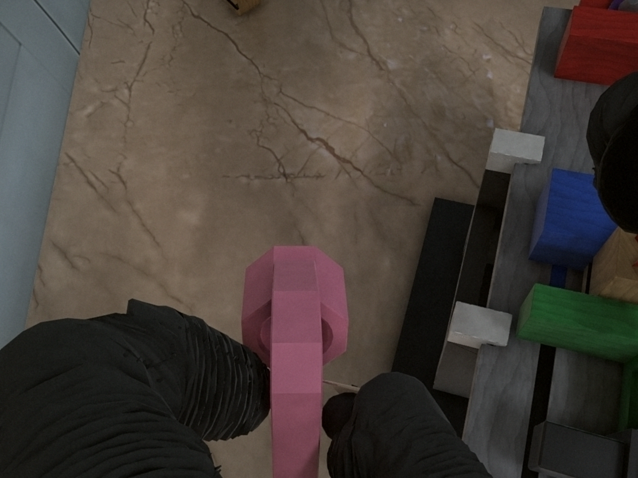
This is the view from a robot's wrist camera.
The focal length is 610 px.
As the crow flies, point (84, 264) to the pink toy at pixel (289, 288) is 0.390 m.
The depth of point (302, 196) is 0.469 m.
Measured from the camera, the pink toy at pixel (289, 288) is 0.117 m away.
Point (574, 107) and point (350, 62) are 0.249 m apart.
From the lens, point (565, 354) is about 0.256 m away.
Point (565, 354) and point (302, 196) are 0.255 m apart.
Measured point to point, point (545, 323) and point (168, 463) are 0.202 m apart.
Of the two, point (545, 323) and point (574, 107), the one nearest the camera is point (545, 323).
